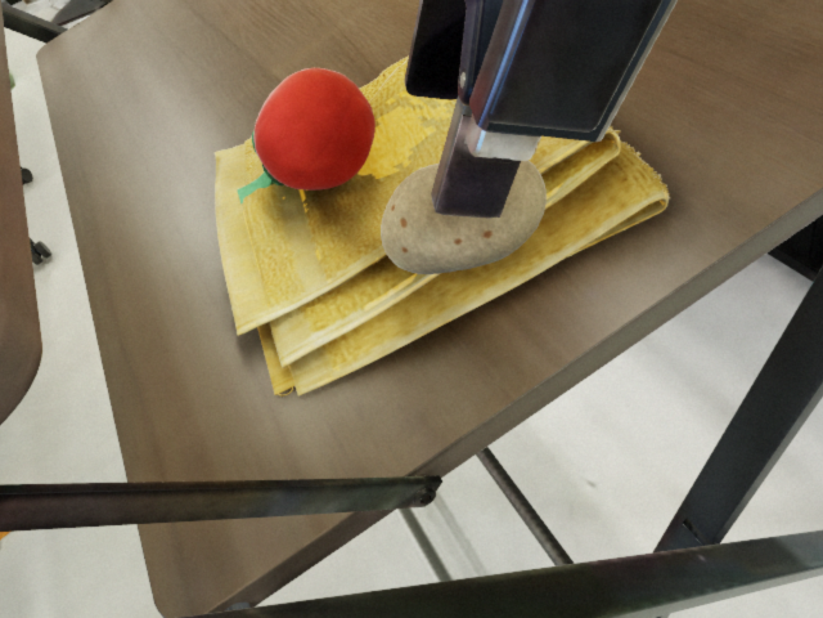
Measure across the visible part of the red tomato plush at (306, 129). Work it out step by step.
Actual size ≈ 5.3 cm
Edge pixels: (252, 139), (373, 119)
Apparent size = √((373 − 252)² + (139 − 119)²) = 123 px
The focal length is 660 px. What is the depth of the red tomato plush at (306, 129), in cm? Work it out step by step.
Distance = focal length × actual size / apparent size = 660 × 5.3 / 123 = 28.4 cm
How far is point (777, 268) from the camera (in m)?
1.006
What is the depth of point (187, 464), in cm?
27.0
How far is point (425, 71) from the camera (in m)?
0.244
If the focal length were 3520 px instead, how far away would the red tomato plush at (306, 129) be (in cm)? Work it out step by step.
Distance = focal length × actual size / apparent size = 3520 × 5.3 / 123 = 151.7 cm
